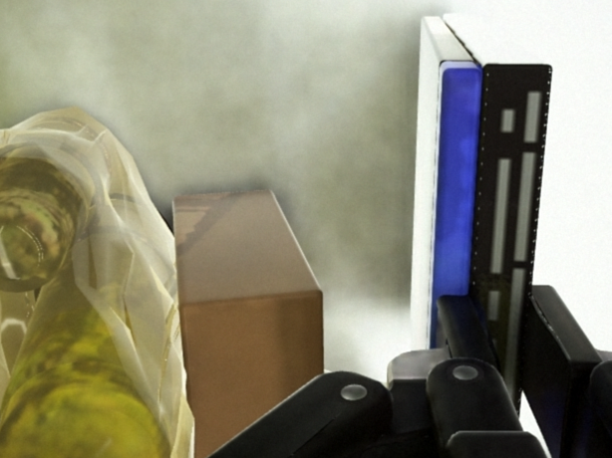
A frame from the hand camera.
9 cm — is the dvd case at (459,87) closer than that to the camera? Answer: no
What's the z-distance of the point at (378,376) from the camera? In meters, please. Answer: 0.358 m
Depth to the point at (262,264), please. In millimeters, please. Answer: 239 mm
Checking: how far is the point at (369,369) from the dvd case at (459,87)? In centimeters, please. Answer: 23.6 cm
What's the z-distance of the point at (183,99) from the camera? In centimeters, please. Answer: 30.0 cm
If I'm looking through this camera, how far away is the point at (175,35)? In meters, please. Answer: 0.292 m
